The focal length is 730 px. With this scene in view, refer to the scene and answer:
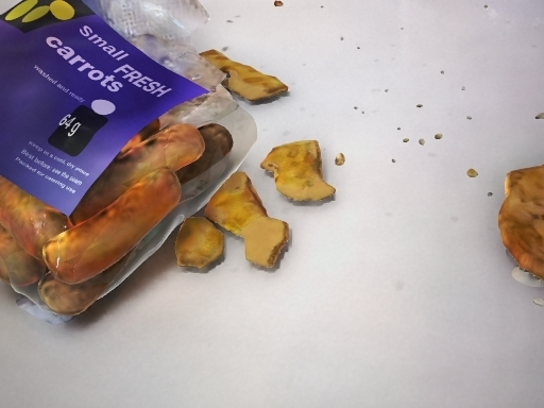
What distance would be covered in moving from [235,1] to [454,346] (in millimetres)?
178

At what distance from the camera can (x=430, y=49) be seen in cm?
24.4

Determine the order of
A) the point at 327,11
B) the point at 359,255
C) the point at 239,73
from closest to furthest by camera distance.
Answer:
the point at 359,255
the point at 239,73
the point at 327,11

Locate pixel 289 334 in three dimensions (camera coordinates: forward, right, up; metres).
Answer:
(0.165, 0.004, -0.029)

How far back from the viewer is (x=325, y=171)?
0.672ft

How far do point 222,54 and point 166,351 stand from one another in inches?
4.77

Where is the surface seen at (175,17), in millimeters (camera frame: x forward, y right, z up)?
(246, -32, 63)

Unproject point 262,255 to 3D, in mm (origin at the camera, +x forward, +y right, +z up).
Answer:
(179, -2, -13)

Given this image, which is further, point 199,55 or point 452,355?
point 199,55

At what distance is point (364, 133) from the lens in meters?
0.215

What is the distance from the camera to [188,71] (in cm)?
24.1

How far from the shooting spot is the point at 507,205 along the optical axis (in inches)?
7.03

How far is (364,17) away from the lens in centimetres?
26.5

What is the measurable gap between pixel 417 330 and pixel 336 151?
0.067m

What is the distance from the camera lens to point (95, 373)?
6.45 inches

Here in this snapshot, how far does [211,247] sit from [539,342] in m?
0.080

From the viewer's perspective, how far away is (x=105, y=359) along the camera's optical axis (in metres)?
0.166

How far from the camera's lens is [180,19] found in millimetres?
246

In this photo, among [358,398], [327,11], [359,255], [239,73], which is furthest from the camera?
[327,11]

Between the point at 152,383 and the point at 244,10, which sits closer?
the point at 152,383

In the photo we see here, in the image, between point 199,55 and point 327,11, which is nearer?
point 199,55

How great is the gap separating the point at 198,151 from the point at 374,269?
51mm
